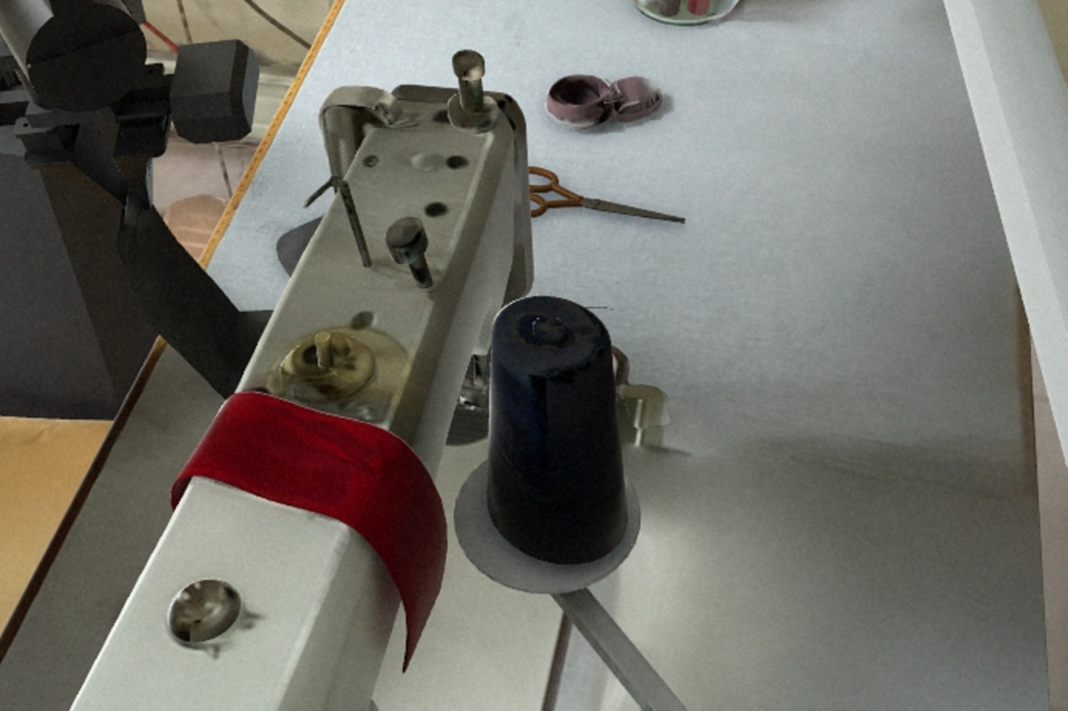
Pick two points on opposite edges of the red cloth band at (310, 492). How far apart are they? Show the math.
Real span ≈ 12.0 cm
Edge pixels: (211, 423), (441, 583)
Span in the image = √((441 - 211)² + (583 - 423)²) = 280 px
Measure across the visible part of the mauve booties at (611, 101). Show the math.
Real span ≈ 9.2 cm
Edge pixels: (546, 101), (662, 101)
Span in the image = 662 - 546 = 116 px
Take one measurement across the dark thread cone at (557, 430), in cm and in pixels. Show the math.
Real span ≈ 5.7 cm
Edge pixels: (489, 430), (620, 430)
Span in the image = 620 - 489 = 131 px
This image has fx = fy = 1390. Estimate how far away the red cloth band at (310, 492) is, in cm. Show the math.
Distance from the camera = focal length · real span / span in the image = 1390 · 12.0 / 280 = 59.6 cm
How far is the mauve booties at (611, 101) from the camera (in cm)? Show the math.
Distance from the camera = focal length · real span / span in the image = 1390 · 9.2 / 116 = 110.2 cm
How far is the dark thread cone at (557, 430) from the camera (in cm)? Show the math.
Distance from the camera = focal length · real span / span in the image = 1390 · 5.7 / 131 = 60.5 cm
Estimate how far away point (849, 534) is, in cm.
81.7
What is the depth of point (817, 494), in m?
0.84
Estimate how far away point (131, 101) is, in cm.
77.7
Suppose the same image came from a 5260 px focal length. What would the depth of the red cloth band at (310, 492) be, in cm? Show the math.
Distance from the camera = focal length · real span / span in the image = 5260 · 12.0 / 280 = 225.4 cm
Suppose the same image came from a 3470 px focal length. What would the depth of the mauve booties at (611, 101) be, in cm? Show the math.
Distance from the camera = focal length · real span / span in the image = 3470 · 9.2 / 116 = 275.2 cm
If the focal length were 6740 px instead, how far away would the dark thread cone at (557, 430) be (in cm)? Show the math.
Distance from the camera = focal length · real span / span in the image = 6740 · 5.7 / 131 = 293.3 cm
